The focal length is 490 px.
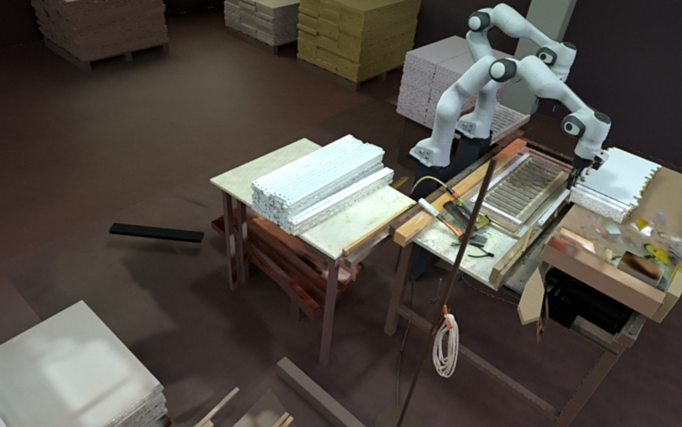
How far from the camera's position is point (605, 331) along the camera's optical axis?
188.9 cm

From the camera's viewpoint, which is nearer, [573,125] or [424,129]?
[573,125]

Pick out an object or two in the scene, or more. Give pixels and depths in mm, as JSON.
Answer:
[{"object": "wooden slat jig", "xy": [545, 171], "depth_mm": 2687}, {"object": "pneumatic nail gun", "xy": [455, 215], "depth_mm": 2258}]

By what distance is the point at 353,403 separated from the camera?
95.53 inches

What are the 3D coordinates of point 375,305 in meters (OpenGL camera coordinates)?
(0.206, -0.555, -2.936)

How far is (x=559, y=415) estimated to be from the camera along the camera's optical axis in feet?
7.233

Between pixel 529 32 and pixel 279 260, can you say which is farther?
pixel 279 260

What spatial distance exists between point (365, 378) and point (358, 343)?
217mm

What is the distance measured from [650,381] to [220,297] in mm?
2459

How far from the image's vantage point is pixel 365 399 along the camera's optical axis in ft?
8.044

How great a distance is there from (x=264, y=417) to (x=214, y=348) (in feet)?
1.783

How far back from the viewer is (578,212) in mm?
2124

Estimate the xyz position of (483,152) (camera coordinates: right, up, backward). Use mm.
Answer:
(868, 372, -2976)

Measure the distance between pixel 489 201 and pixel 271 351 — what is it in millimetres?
1388

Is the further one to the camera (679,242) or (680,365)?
(680,365)

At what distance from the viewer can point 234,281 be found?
2900mm

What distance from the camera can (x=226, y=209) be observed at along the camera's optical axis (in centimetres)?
254.9

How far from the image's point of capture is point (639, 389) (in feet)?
8.649
